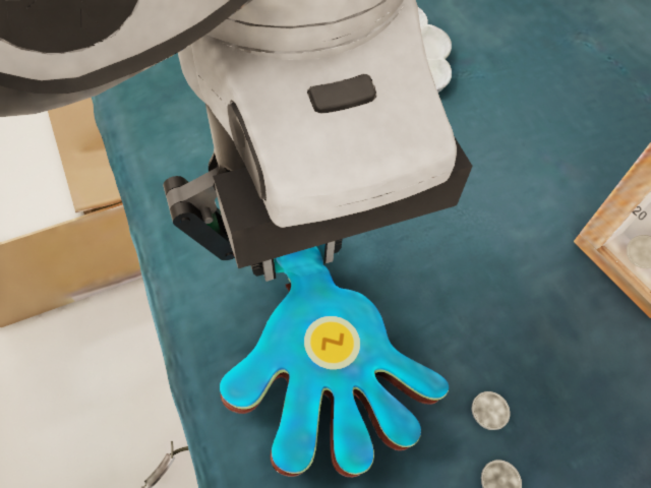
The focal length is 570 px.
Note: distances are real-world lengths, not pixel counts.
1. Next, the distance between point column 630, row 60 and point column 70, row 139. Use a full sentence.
Going straight from point column 630, row 60 to point column 70, row 139 covers 0.888 meters.
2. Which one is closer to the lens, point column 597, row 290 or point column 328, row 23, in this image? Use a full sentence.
Comparing point column 597, row 290 and point column 328, row 23, the smaller distance from the camera belongs to point column 328, row 23.
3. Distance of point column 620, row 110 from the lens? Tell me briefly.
Point column 620, row 110 is at a depth of 0.518 meters.
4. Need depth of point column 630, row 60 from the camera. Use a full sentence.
The distance between the lens and point column 630, row 60 is 0.552 meters.
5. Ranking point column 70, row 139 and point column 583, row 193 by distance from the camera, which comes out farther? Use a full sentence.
Between point column 70, row 139 and point column 583, row 193, the greater distance from the camera belongs to point column 70, row 139.
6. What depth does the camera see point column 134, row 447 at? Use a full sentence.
Point column 134, row 447 lies at roughly 0.993 meters from the camera.
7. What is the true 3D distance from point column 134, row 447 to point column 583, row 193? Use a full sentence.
The Euclidean distance from point column 134, row 447 to point column 583, row 193 measures 0.855 meters.
